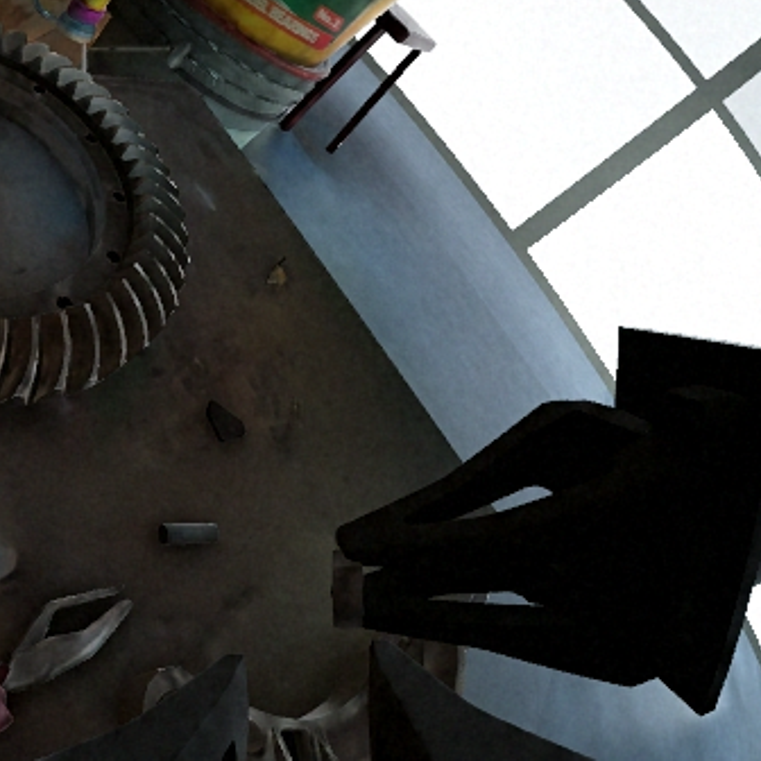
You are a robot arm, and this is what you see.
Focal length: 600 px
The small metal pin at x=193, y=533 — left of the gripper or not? Yes
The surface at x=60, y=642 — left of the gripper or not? Yes
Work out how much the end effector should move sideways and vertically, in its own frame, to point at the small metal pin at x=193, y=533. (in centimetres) Left: 6.0 centimetres, down: 6.1 centimetres
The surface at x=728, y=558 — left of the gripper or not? No
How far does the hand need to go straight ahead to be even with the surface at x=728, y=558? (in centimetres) 3.0 centimetres
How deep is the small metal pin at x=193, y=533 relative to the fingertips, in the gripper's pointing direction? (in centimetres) 18.4 centimetres
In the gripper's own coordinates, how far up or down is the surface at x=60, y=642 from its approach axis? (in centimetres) Down: 7.8 centimetres
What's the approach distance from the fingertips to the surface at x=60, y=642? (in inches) 4.2 inches
